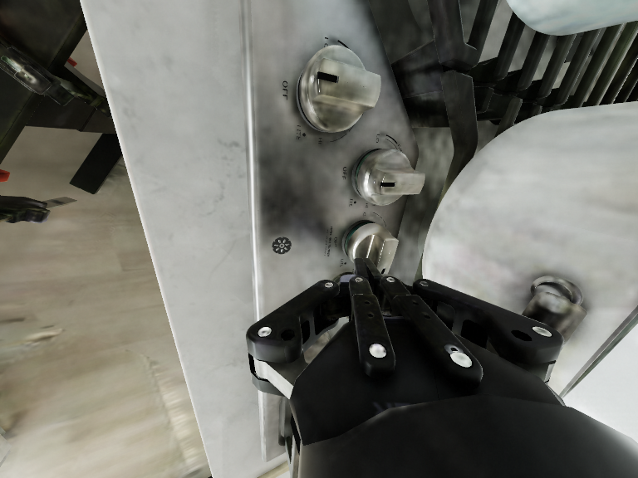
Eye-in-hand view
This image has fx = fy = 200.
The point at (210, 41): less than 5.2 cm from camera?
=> nope
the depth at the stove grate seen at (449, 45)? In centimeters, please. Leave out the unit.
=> 12.0
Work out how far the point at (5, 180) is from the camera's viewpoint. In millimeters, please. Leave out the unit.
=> 335
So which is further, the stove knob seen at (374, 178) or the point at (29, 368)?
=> point at (29, 368)
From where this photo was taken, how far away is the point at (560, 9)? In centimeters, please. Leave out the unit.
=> 10.7
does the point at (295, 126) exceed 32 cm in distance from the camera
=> nope
